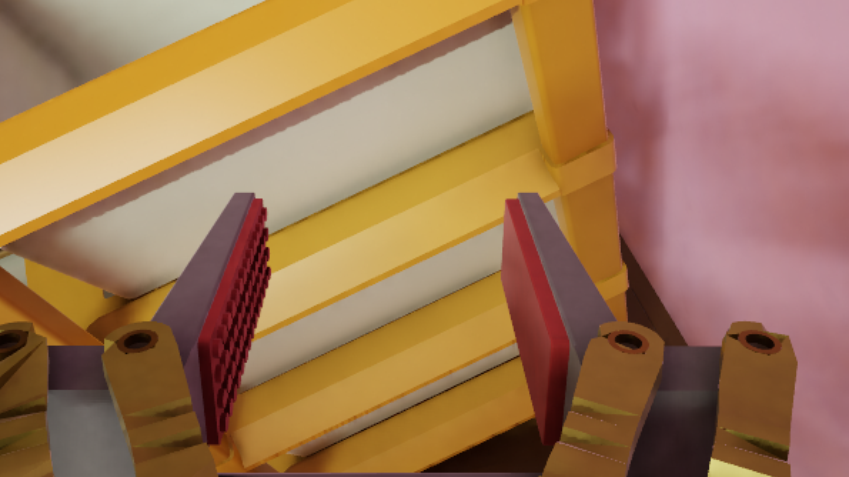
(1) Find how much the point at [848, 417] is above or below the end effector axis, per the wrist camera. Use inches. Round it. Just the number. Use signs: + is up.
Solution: -8
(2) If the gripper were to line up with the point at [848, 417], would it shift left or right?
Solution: right
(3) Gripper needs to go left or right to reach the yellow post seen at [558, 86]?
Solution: right
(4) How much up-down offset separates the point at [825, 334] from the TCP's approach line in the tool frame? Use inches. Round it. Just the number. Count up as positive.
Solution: -6
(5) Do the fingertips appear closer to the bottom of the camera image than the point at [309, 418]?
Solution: Nope
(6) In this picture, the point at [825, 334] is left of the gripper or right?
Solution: right
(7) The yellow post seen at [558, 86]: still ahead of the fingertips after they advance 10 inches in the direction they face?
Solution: Nope
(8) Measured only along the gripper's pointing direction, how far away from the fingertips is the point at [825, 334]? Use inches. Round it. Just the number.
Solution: 7
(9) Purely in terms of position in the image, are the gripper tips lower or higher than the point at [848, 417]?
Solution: Higher
